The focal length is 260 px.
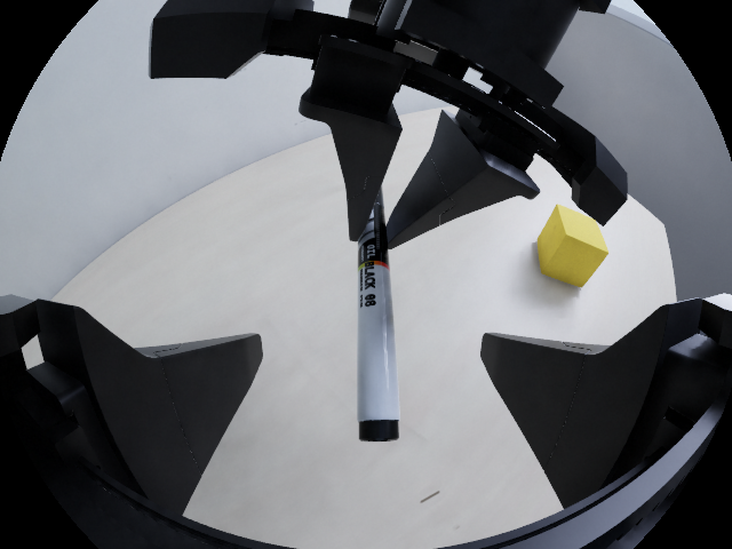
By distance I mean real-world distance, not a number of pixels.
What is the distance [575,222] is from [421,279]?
183mm

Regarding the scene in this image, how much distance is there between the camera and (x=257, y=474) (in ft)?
0.440

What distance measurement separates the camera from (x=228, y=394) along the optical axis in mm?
68

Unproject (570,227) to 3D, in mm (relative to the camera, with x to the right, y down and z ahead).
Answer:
(206, -48, 207)

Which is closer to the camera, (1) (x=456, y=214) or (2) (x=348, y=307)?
(1) (x=456, y=214)

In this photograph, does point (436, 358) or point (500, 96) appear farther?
point (436, 358)

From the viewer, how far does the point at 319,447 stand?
15.0cm

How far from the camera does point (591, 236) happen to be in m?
0.201

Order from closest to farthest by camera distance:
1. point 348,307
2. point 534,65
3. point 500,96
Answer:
point 534,65
point 500,96
point 348,307

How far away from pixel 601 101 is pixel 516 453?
137.0cm

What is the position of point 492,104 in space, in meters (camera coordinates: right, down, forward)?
(0.040, -0.053, 0.064)

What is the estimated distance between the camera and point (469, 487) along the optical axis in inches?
5.05

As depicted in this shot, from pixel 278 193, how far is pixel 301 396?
0.263 m

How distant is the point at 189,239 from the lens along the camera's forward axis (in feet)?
0.917

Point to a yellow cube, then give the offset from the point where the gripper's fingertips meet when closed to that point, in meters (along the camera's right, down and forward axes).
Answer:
[571, 246], offset (0.200, -0.057, 0.109)

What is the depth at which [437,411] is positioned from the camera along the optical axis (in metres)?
0.166

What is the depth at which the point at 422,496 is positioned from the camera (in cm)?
12.7

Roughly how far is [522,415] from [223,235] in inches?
12.69
